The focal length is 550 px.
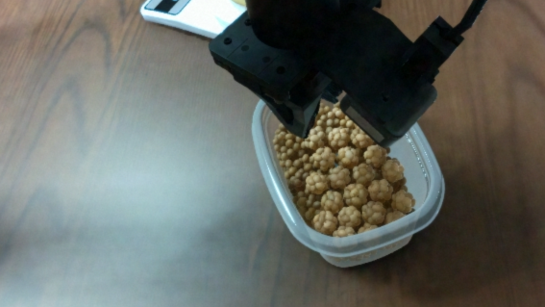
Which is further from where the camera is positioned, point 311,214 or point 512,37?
point 512,37

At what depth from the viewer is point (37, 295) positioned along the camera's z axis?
18.52 inches

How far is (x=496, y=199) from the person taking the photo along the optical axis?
454mm

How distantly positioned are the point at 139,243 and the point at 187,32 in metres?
0.264

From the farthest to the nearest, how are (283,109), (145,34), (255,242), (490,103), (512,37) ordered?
(145,34) → (512,37) → (490,103) → (255,242) → (283,109)

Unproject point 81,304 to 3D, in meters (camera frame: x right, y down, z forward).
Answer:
(-0.161, 0.127, 0.460)

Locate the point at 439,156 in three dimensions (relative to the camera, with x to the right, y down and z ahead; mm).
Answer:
(147, 2, 485)

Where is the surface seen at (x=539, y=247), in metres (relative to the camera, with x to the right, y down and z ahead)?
(0.206, 0.072, 0.427)

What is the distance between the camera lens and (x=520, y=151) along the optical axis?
0.475 m

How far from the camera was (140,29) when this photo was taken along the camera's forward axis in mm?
645

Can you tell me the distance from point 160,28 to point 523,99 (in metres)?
0.400

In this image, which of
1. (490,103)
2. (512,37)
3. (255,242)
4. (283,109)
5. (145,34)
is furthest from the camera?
(145,34)

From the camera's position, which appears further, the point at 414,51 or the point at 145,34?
the point at 145,34

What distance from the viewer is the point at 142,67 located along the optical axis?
60.8 centimetres

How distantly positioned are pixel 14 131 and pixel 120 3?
209 mm

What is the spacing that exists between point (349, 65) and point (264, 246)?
0.675 feet

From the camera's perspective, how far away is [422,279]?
427 mm

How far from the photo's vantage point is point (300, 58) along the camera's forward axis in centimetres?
32.7

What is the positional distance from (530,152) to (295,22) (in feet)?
0.892

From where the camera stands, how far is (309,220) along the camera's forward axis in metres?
0.438

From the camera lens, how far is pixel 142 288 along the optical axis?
0.459m

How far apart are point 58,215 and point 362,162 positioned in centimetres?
28.9

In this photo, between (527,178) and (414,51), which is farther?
(527,178)
